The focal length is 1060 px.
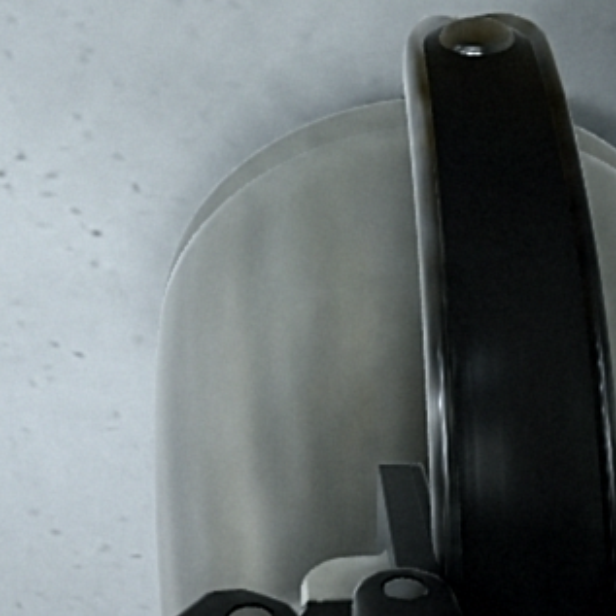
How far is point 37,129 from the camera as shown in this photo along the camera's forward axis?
0.29 m

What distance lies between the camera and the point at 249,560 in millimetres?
196

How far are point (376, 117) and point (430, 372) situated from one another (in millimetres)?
132

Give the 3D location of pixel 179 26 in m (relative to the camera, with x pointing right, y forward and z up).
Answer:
(-0.033, 0.274, 0.074)

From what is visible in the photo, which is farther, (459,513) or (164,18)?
(164,18)

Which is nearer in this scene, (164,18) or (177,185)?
(164,18)

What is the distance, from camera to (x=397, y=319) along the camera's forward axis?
0.21m

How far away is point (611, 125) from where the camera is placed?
0.954ft

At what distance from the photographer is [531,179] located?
0.15m

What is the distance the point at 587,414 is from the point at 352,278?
0.303 feet

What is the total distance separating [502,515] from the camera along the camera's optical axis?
133 mm

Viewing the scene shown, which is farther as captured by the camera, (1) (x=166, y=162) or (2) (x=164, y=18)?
(1) (x=166, y=162)

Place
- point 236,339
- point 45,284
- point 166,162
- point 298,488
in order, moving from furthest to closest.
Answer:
point 45,284 → point 166,162 → point 236,339 → point 298,488

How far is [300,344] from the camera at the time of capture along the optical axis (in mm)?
217

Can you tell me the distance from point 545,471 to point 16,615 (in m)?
0.32

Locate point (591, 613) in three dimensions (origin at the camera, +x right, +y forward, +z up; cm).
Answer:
(3.5, 13.1, -3.7)

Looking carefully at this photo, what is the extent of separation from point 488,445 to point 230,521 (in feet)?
0.27

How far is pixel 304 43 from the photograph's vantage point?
0.908 feet

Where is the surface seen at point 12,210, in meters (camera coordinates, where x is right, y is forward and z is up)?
(-0.086, 0.305, 0.028)

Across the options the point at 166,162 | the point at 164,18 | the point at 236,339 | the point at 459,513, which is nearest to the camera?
the point at 459,513

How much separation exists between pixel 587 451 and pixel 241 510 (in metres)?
0.09

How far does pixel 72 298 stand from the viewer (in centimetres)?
32.3

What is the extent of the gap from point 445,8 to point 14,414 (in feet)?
0.62
